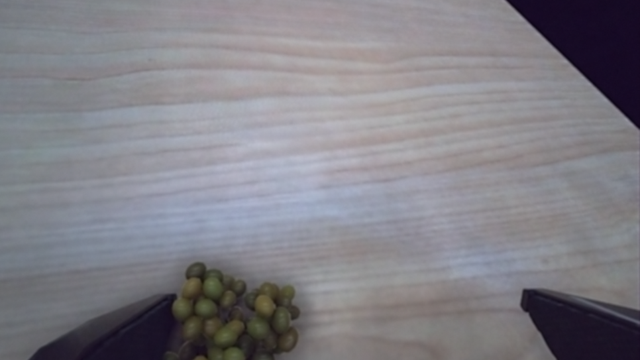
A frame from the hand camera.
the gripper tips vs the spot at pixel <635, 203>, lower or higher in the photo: Lower
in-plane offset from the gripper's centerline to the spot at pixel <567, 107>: Right 136 millimeters / up 40 millimeters
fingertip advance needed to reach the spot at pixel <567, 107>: 110 millimeters
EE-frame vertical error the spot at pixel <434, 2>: Up 107 millimeters
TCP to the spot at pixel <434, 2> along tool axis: 168 millimeters
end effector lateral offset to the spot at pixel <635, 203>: Right 137 millimeters
